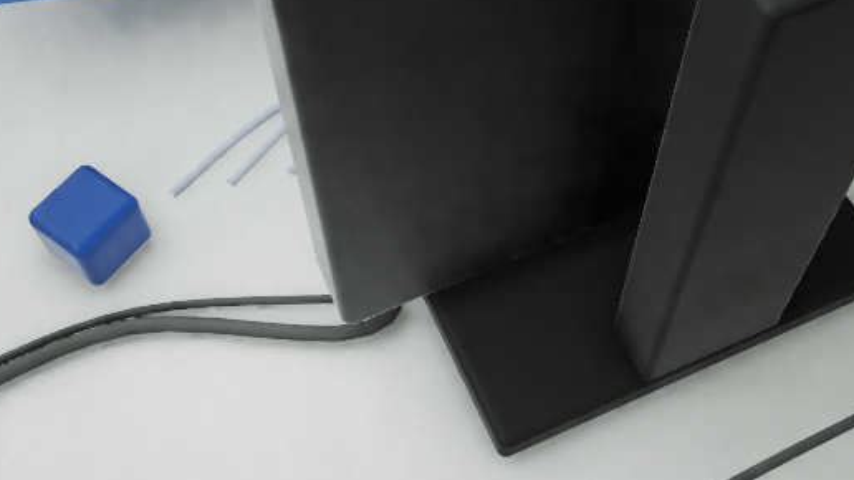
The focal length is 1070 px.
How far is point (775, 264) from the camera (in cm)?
48.3
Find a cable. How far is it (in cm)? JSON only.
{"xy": [267, 331], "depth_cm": 57.7}
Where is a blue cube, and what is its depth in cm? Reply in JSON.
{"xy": [85, 207], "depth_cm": 58.8}
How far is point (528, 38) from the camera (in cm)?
40.6
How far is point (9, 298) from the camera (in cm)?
60.4
